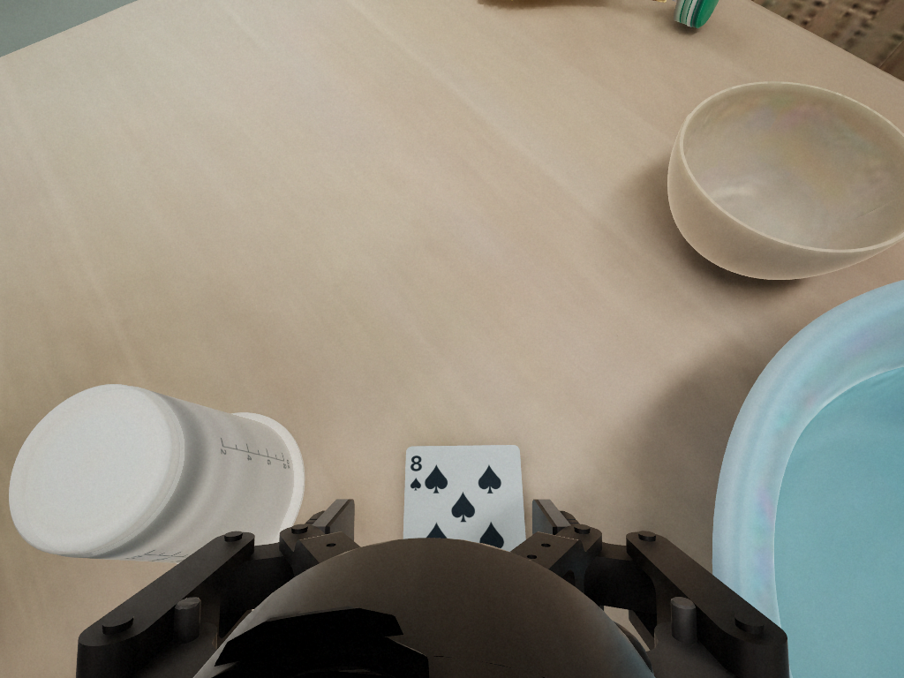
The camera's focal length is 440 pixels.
Is the gripper currently to the right of the small beige bowl at 737,189, so that it must move left? Write 1 for yes and 0 for no. -> 0
Is the gripper currently to the right of pixel 718,220, so that it must move left? Write 1 for yes and 0 for no. -> 0
Is the gripper currently to the right of pixel 851,221, so that it must move left? Write 1 for yes and 0 for no. -> 0
Is the gripper currently to the right of pixel 763,266, so that it must move left? Write 1 for yes and 0 for no. -> 0
